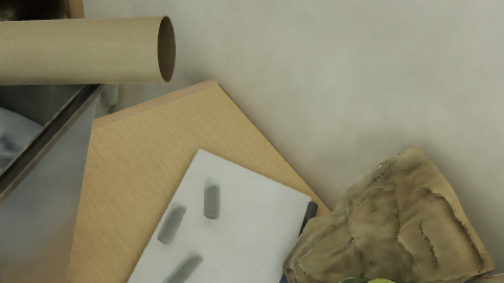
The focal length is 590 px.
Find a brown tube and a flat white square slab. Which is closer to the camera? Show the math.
Brown tube: at (22, 54), depth ≈ 41.5 cm
Flat white square slab: at (200, 253), depth ≈ 79.0 cm
Compare the depths: 41.5 < 79.0
Closer: brown tube
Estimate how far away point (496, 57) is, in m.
0.609
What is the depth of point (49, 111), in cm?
51.1
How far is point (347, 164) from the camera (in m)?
0.841
